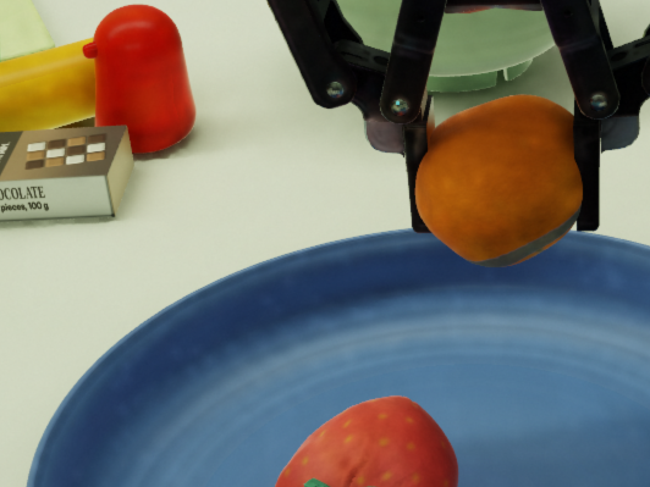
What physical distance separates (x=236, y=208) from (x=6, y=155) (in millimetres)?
103

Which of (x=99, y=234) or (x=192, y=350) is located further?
(x=99, y=234)

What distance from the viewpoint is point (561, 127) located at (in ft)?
1.54

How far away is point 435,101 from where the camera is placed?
2.505ft

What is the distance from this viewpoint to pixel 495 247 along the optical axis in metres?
0.47

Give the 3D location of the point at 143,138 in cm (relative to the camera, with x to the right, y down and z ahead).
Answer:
(-8.1, -4.7, 73.6)

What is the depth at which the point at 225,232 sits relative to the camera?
676 millimetres

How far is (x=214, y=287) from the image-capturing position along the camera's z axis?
0.57 metres

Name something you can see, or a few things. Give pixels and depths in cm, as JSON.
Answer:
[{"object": "small orange toy", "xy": [500, 172], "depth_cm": 46.0}]

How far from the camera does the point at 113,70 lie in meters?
0.73

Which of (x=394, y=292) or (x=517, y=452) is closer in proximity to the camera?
(x=517, y=452)

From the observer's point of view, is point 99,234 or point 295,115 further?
point 295,115

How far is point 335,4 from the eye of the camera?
0.48 metres

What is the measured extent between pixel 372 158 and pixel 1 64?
178 mm

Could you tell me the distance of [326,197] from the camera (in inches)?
27.32

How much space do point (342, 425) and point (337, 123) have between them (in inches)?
12.35

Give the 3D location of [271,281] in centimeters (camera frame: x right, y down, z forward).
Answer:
(-1.9, 1.3, 57.7)

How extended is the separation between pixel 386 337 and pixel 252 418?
0.06m
